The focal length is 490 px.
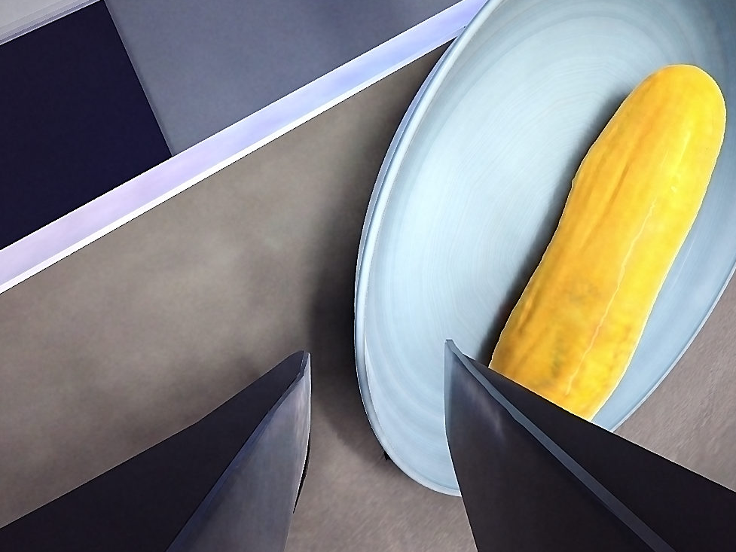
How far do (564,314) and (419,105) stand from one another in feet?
0.300

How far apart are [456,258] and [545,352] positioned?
0.141 feet

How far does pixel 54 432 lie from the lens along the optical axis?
4.69 inches

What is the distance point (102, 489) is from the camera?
0.050 m

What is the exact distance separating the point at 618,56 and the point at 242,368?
0.511ft

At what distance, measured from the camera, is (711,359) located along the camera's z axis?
0.328 meters

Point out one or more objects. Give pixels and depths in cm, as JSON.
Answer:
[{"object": "yellow vegetable", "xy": [629, 179], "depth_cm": 15.1}]

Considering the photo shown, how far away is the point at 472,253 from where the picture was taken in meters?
0.165

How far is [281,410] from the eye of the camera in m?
0.075

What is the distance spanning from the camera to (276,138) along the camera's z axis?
0.120 metres

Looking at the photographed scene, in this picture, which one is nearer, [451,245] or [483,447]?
[483,447]

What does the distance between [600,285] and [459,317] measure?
0.151ft

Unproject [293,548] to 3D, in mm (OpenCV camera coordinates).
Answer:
(-28, 102, 182)

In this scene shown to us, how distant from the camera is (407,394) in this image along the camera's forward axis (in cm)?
17.1

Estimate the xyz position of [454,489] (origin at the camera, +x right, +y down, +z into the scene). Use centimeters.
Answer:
(3.0, 7.5, 17.2)

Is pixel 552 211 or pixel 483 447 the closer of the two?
pixel 483 447

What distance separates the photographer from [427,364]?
175mm

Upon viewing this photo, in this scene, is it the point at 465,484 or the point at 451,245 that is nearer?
the point at 465,484
